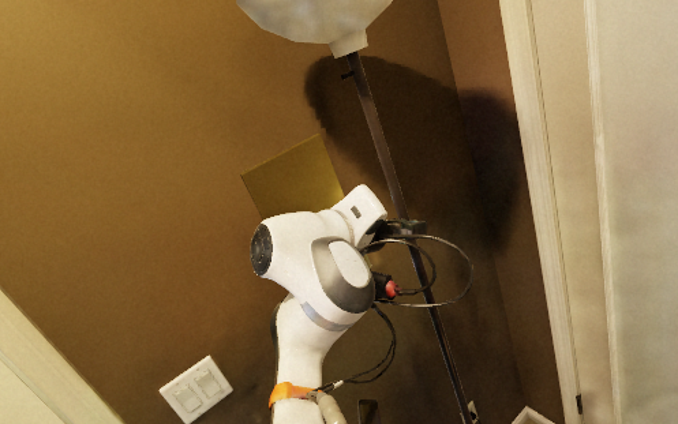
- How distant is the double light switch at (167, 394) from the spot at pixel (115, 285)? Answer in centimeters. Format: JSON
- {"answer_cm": 26.1}
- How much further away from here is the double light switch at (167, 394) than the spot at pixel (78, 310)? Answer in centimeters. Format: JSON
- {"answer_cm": 10.2}
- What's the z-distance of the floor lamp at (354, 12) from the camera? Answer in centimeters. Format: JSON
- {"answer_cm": 49.7}
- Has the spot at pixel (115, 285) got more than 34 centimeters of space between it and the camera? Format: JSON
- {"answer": true}
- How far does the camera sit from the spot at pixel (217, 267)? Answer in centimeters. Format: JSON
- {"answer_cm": 77.0}
